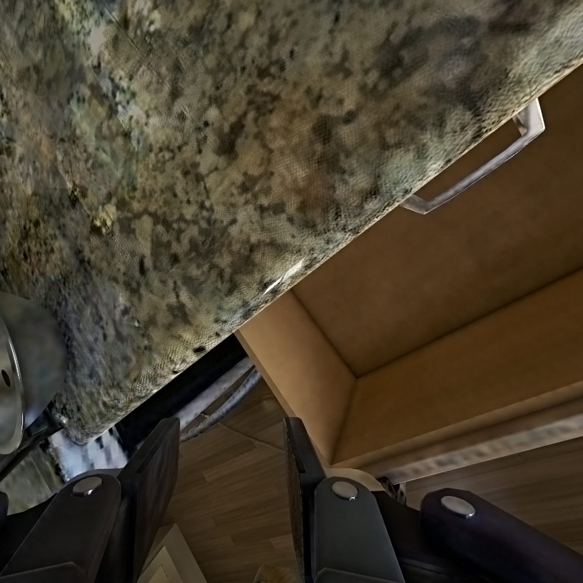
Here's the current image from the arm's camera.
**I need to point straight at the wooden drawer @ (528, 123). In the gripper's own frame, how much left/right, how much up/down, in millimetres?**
right: 167, up: 154

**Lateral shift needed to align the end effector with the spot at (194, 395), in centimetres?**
left: 7.4

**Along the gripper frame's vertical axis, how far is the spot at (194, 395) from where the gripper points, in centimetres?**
down: 7.3

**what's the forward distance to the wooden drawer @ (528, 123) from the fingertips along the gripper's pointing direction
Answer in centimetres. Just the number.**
3.8

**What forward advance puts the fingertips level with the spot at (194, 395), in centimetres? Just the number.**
30.0

